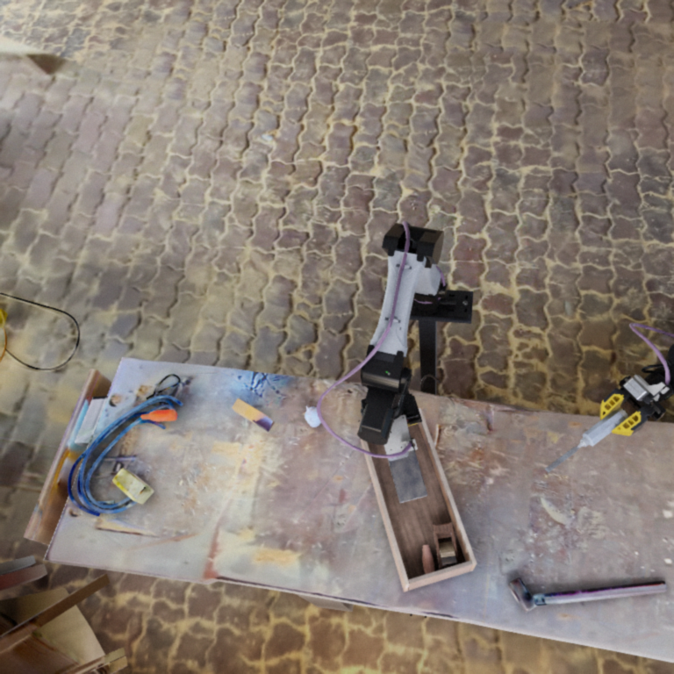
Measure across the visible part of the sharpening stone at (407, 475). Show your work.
True span ≈ 5.8 cm
Endpoints: (393, 480), (421, 472)
Span in the image = √((421 - 393)² + (480 - 472)²) = 29 px
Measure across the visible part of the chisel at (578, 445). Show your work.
True span ≈ 20.2 cm
Endpoints: (546, 470), (625, 411)
Span in the image = √((625 - 546)² + (470 - 411)²) = 99 px
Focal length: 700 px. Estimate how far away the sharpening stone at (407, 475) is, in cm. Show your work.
Depth = focal length · true span / span in the image = 700 · 5.8 / 29 = 140.0 cm
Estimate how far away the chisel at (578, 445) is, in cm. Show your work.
Depth = focal length · true span / span in the image = 700 · 20.2 / 99 = 142.8 cm
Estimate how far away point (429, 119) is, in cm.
289.5
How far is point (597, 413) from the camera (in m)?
2.241
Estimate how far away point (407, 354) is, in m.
2.417
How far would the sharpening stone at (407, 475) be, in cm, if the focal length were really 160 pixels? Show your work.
Depth = focal length · true span / span in the image = 160 · 5.8 / 29 = 32.0 cm
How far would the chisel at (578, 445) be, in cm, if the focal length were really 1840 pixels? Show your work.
Depth = focal length · true span / span in the image = 1840 · 20.2 / 99 = 375.4 cm
